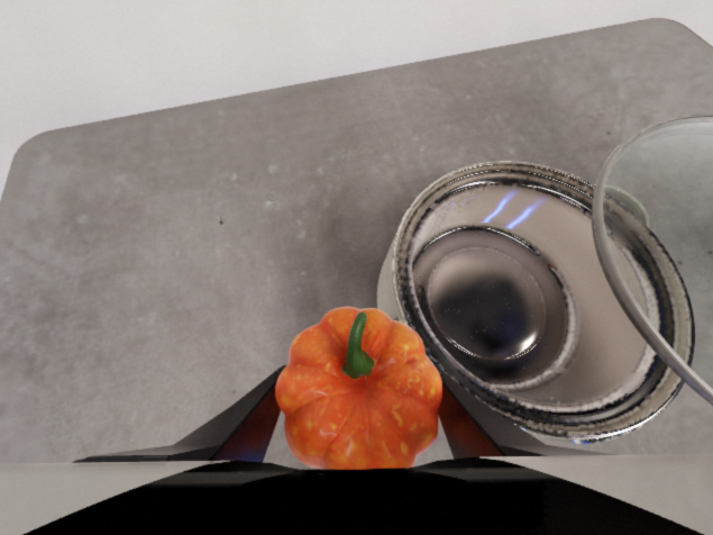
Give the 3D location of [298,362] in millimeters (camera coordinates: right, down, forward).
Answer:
(-26, 43, 114)

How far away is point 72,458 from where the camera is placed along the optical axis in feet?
0.909

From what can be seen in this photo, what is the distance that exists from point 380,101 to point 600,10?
1.742 ft

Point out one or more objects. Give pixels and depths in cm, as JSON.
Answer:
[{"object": "orange pumpkin", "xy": [343, 387], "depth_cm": 10.7}]

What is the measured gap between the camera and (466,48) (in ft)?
1.760

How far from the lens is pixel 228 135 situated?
0.453 metres

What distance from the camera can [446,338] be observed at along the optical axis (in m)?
0.277

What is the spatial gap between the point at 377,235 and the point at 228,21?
0.409 m

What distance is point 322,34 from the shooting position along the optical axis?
44.6cm

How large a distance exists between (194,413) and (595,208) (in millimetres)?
418

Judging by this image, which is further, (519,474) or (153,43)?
(153,43)

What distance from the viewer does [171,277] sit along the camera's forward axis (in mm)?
354

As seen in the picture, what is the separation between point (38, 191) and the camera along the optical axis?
41.1 cm

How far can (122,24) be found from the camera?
0.370m

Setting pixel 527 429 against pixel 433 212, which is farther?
pixel 433 212

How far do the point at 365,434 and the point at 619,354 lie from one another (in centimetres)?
25.0

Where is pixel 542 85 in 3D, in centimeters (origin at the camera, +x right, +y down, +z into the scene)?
(36.5, -35.4, 49.7)

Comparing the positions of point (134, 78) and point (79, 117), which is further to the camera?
point (79, 117)
